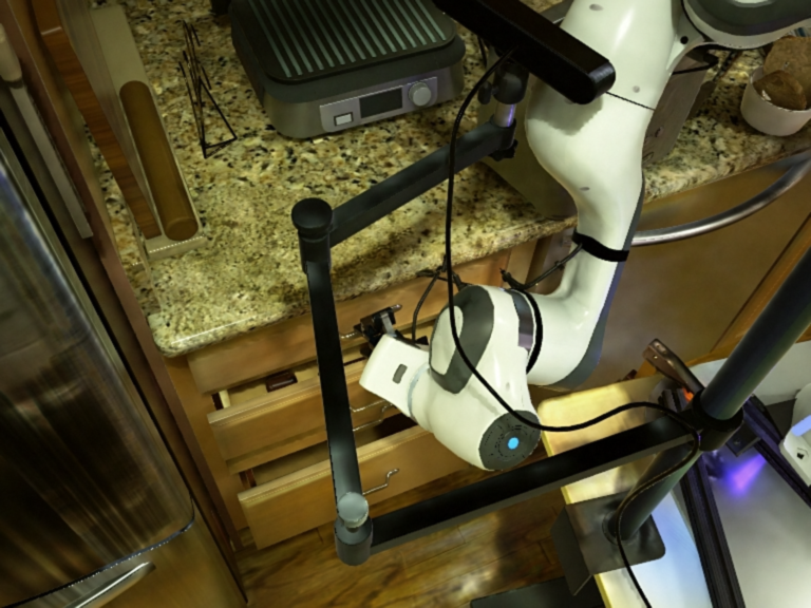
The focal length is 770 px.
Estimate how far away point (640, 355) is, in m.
1.663
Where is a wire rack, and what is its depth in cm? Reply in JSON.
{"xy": [203, 140], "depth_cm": 107.4}
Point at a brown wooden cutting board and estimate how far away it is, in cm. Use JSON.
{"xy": [95, 96], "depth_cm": 76.3}
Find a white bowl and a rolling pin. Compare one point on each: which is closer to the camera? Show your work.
White bowl: pixel (777, 116), depth ≈ 109.5 cm
Rolling pin: pixel (151, 151), depth ≈ 97.9 cm
Comparison: 97.9 < 109.5
Answer: rolling pin
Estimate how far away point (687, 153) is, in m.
1.107
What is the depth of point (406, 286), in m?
1.059
